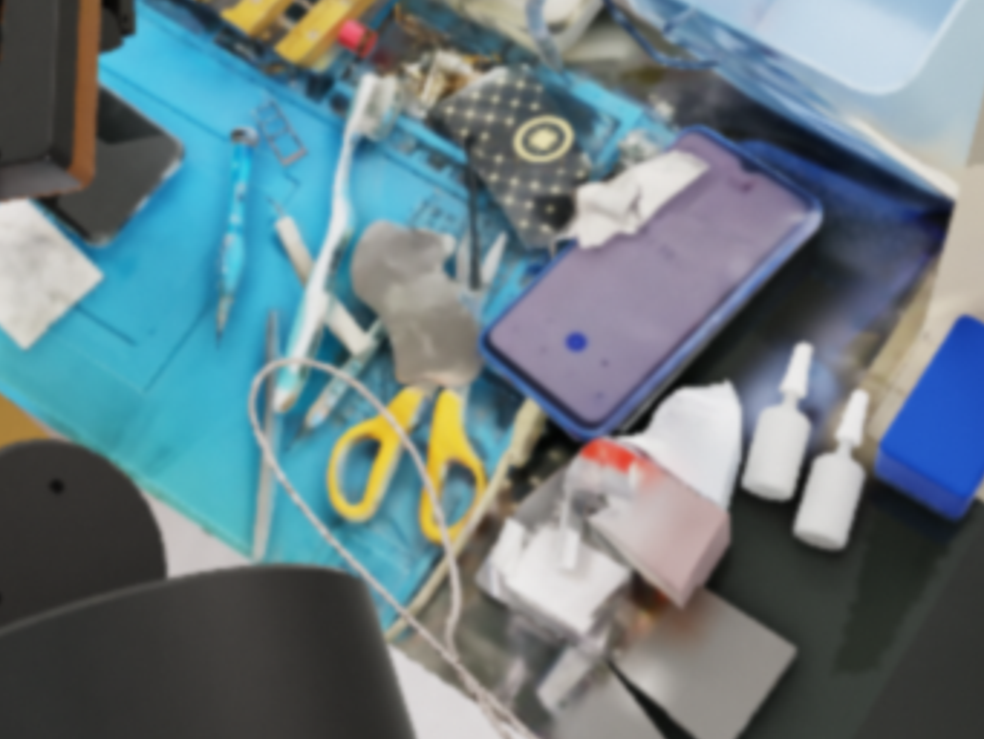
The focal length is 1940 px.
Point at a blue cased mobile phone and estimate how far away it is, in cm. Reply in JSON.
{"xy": [569, 333], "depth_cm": 93.0}
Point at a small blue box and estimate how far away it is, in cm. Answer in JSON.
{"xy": [962, 443], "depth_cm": 86.2}
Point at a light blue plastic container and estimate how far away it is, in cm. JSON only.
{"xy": [855, 1], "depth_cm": 99.2}
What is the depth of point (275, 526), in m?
0.944
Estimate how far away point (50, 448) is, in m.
0.592
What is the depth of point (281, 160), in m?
1.015
